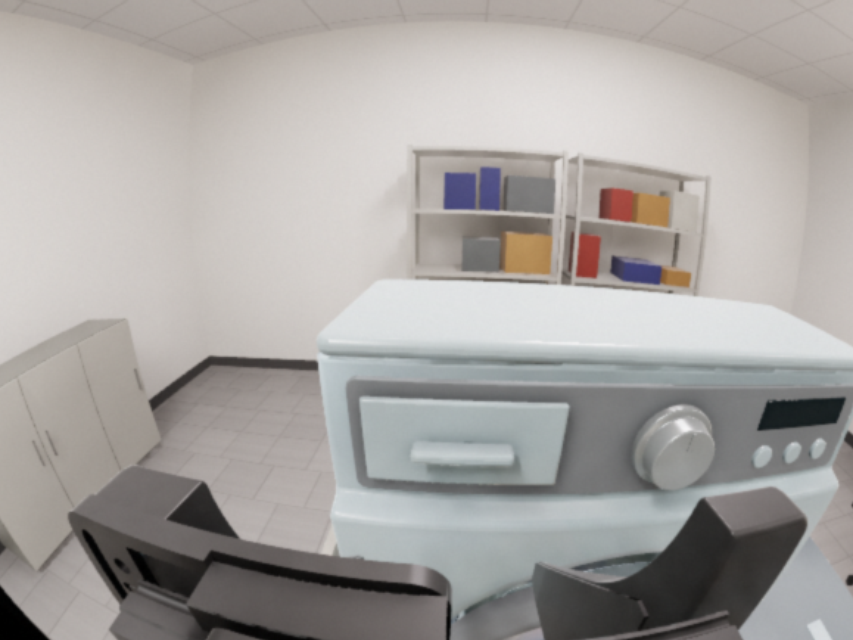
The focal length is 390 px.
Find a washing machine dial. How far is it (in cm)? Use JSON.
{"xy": [687, 450], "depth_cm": 17.0}
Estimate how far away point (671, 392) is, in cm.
17.9
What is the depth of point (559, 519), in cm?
19.9
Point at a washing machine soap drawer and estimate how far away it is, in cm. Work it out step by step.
Position in the image: (460, 432)
Edges: (364, 438), (562, 445)
Span in the image = sqrt((562 - 364)**2 + (445 - 438)**2) = 198 px
Physical span ~ 9.9 cm
Distance from the camera = focal length * physical span / span in the image = 390 * 9.9 / 198 = 19.5 cm
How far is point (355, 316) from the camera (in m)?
0.210
